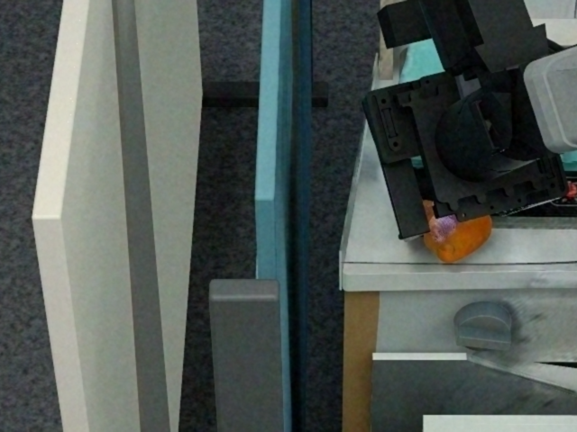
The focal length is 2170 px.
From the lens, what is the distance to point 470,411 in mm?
1641

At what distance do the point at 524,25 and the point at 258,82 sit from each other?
1286 mm

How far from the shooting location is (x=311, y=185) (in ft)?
8.217

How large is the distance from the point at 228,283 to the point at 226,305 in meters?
0.014

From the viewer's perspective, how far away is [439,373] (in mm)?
1609

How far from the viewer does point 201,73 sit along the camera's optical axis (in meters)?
2.645

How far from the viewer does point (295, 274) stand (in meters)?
1.813

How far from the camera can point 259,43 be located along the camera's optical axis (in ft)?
8.799

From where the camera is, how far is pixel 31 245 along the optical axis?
2446 millimetres

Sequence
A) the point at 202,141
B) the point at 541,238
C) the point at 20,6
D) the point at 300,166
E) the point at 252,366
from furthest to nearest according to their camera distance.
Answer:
1. the point at 20,6
2. the point at 202,141
3. the point at 300,166
4. the point at 541,238
5. the point at 252,366

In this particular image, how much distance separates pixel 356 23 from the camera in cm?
270.5

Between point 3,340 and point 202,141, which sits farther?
point 202,141

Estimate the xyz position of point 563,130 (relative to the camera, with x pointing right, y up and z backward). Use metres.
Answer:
(0.157, 0.048, -1.233)

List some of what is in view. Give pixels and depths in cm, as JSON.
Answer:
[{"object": "oven knob", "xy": [482, 319], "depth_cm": 155.6}]

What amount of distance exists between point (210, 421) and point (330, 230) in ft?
0.997

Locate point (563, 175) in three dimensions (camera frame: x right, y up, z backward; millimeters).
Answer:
(187, 27, -1473)

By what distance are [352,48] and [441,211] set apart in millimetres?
1249

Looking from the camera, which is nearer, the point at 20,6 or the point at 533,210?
the point at 533,210
